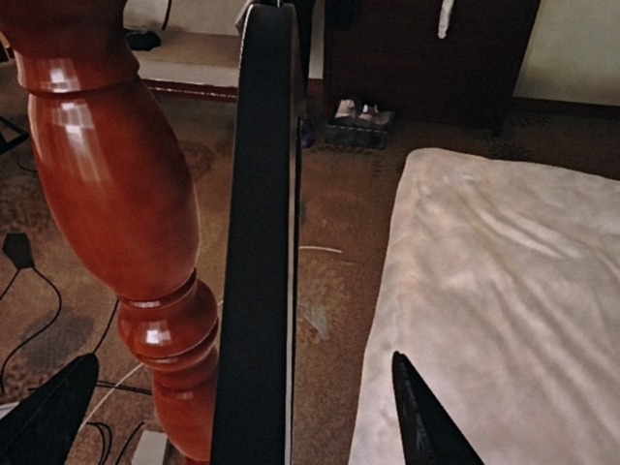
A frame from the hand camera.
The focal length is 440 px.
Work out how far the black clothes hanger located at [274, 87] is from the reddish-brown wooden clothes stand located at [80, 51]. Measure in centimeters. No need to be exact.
Roughly 11 centimeters
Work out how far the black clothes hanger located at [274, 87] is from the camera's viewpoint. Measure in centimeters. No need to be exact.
Roughly 11 centimeters
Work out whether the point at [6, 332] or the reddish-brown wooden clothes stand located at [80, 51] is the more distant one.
The point at [6, 332]
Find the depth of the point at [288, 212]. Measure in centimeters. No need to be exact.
Roughly 10 centimeters
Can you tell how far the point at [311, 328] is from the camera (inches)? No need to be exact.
Roughly 64 inches
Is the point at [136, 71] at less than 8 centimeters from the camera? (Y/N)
N
